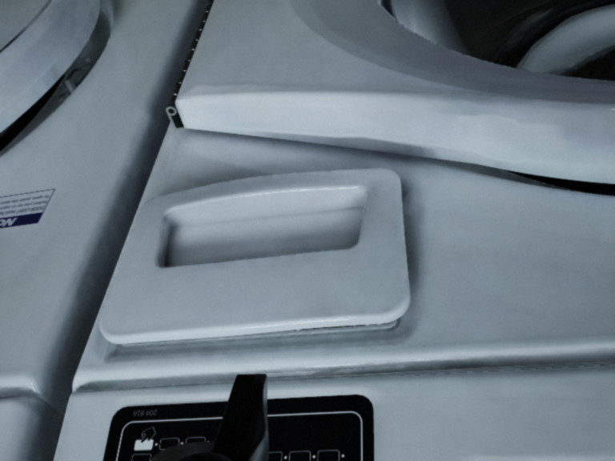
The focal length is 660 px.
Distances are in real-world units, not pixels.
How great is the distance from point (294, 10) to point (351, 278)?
206 millimetres

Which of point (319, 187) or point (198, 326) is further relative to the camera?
point (319, 187)

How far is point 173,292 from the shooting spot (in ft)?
0.963

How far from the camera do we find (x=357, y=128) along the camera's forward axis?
13.62 inches

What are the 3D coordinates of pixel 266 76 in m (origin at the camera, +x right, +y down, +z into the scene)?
(-0.023, -0.086, 0.370)

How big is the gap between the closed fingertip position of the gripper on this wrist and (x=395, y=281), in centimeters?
10.6

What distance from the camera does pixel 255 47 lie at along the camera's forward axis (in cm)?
39.6

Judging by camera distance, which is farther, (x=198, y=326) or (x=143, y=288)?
(x=143, y=288)

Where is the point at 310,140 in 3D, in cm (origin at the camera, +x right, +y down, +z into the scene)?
(0.2, -5.0, 36.7)

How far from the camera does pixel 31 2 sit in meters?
0.490

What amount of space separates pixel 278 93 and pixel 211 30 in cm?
11.5

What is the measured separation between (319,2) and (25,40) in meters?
0.208

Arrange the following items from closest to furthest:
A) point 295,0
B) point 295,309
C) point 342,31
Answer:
point 295,309 < point 342,31 < point 295,0

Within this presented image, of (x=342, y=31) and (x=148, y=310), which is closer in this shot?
(x=148, y=310)

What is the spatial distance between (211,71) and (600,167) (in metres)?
0.226

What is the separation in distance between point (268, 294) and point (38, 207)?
0.613 feet

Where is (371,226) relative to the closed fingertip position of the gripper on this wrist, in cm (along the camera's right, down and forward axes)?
(-0.5, -4.2, 12.9)

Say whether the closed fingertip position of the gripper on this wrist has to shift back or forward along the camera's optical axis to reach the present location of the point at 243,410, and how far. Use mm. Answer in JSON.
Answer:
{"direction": "back", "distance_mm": 33}

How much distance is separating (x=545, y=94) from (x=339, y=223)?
0.358ft

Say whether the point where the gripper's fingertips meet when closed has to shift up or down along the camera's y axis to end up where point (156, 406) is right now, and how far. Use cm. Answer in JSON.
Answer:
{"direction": "down", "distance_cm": 3.2}

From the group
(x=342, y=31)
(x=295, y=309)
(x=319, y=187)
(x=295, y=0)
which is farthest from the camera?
(x=295, y=0)

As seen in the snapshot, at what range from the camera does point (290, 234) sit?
0.318 m

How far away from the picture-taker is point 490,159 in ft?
1.056

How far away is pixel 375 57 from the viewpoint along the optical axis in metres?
0.349

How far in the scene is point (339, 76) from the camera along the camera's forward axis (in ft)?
1.132

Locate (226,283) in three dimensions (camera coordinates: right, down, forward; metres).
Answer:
(-0.036, 0.023, 0.289)

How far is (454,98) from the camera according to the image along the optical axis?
30.8 centimetres
